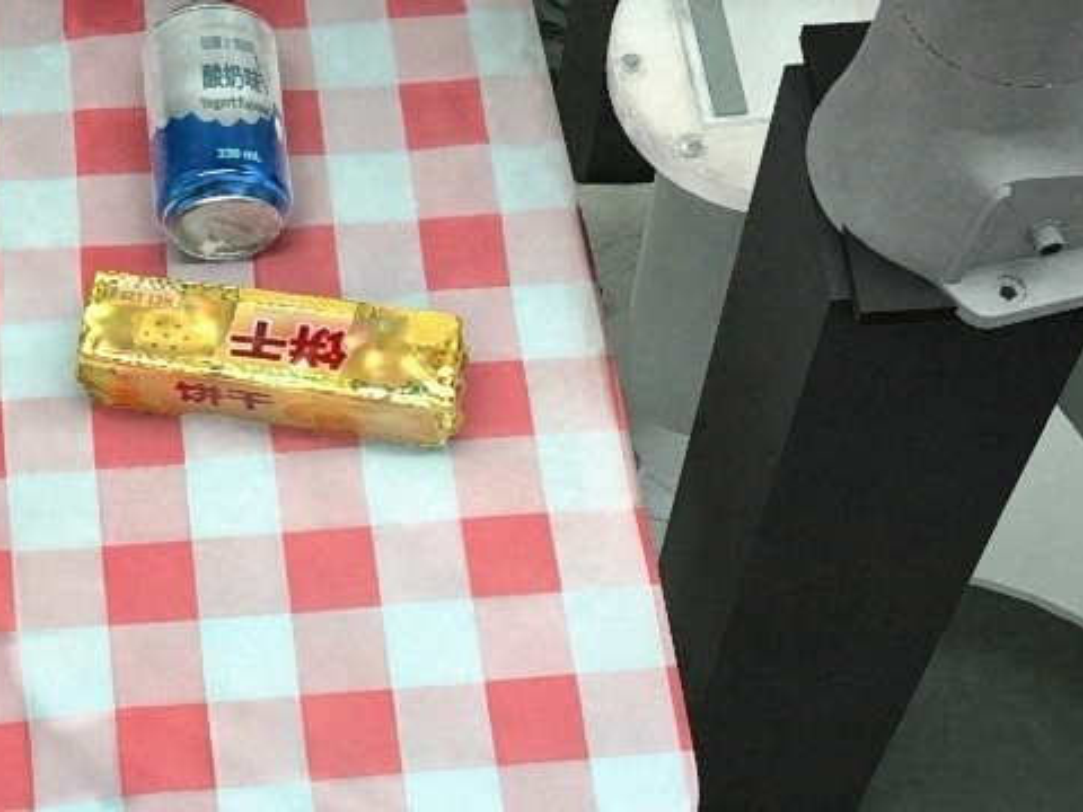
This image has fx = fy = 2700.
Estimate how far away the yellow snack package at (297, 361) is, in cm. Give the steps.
True span ~ 17.6 cm
Opposite edges: (79, 334), (464, 382)
Span in pixels = sqrt((464 - 79)**2 + (382 - 334)**2) = 388 px
Depth = focal length * true span / span in pixels = 2700 * 17.6 / 388 = 122.5 cm
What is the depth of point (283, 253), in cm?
129.6
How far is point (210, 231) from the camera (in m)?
1.28
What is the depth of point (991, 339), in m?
1.35
